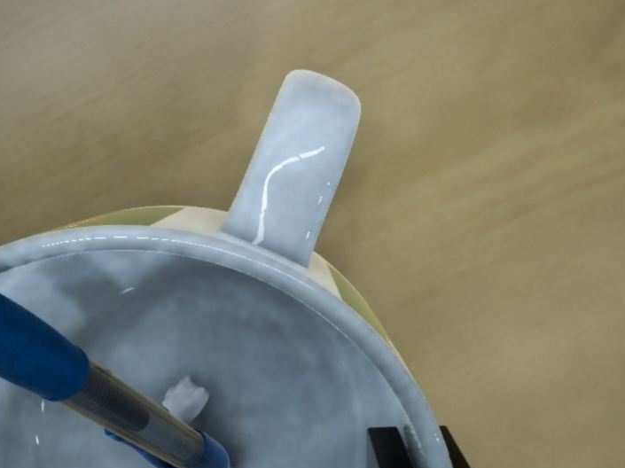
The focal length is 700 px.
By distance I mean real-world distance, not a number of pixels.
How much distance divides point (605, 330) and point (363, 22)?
5.13 inches

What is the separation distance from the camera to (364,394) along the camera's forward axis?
7.58 inches

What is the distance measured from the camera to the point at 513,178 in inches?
8.96

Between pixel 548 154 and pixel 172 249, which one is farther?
pixel 548 154

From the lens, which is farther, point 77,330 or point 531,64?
point 531,64

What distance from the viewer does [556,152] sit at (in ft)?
0.746

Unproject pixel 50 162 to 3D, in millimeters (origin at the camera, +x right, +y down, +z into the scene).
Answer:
(-80, -22, 215)

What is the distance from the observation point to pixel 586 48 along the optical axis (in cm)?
22.4

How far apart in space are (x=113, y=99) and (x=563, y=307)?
0.160 meters

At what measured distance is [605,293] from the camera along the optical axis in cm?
23.5

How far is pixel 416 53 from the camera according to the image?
0.720 feet

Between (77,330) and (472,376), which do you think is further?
(472,376)

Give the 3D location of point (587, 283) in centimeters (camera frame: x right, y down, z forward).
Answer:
(9.2, 1.6, 23.4)

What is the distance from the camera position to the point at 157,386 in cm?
20.5

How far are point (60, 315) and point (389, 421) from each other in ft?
0.307

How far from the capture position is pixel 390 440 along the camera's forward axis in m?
0.154
